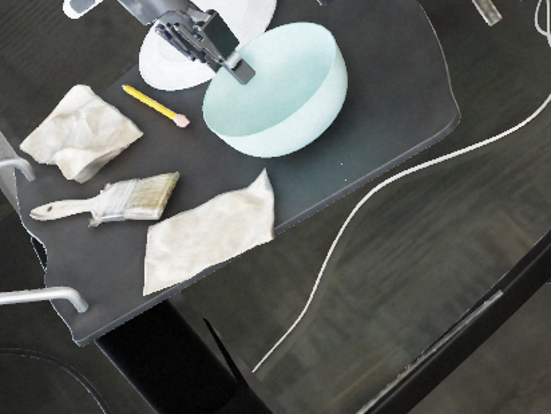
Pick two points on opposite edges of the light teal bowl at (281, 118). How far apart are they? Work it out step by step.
Actual span: about 17.2 cm
Edge pixels: (228, 143), (334, 37)
Span in pixels = sqrt((334 - 228)^2 + (143 - 37)^2) = 150 px
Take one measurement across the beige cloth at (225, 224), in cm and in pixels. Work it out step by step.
Actual span: about 16.7 cm
Edge pixels: (144, 266), (274, 200)
Span in pixels = sqrt((274 - 144)^2 + (266 - 200)^2) = 146 px
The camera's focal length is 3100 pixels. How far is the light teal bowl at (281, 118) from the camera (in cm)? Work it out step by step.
Depth = focal length * actual span / span in pixels = 3100 * 17.2 / 150 = 355.5 cm
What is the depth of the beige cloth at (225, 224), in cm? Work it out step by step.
Depth = focal length * actual span / span in pixels = 3100 * 16.7 / 146 = 354.6 cm
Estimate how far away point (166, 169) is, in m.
3.57
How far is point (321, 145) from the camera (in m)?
3.43
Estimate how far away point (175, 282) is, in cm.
340.7
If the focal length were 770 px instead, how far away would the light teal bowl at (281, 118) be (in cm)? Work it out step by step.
Depth = focal length * actual span / span in pixels = 770 * 17.2 / 150 = 88.3 cm
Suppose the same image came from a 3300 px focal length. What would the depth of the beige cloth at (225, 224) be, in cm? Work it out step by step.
Depth = focal length * actual span / span in pixels = 3300 * 16.7 / 146 = 377.5 cm
